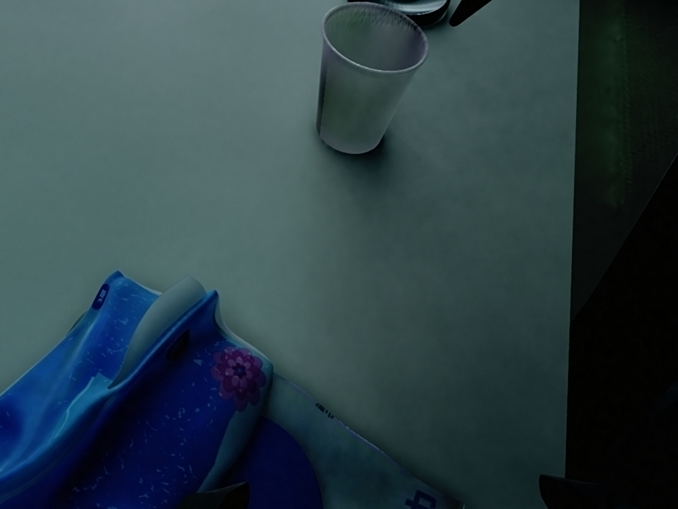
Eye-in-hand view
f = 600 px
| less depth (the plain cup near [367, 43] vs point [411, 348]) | point [411, 348] |
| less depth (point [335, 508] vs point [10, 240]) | point [335, 508] |
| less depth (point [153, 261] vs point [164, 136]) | point [153, 261] |
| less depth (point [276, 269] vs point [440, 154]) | point [276, 269] |
